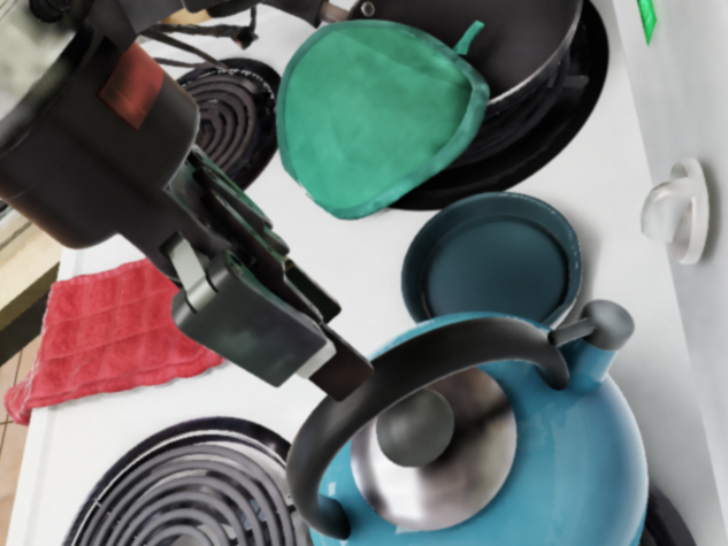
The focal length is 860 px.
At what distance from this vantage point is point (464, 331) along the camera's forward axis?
0.405m

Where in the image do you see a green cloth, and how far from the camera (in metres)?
(347, 105), 0.707 metres

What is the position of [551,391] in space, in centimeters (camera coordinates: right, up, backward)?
(9.9, -6.3, -46.2)

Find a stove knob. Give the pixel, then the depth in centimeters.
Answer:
[668, 215], 39.0 centimeters

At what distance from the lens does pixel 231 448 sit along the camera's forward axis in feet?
2.117

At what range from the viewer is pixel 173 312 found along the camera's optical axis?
0.288m

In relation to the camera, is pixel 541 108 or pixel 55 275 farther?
pixel 55 275

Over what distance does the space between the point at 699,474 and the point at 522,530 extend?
0.145 meters

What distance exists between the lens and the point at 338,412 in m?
0.397

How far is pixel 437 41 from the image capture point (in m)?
0.719

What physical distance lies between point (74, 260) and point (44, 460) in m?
0.196

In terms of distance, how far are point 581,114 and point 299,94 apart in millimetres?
241

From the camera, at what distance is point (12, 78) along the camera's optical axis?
258 mm

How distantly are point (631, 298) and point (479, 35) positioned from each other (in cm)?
27.8

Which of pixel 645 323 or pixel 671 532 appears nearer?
pixel 671 532

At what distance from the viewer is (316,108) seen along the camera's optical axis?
0.737m

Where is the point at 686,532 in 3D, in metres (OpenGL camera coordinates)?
(0.184, -0.149, -0.502)

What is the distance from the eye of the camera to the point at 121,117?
11.12 inches
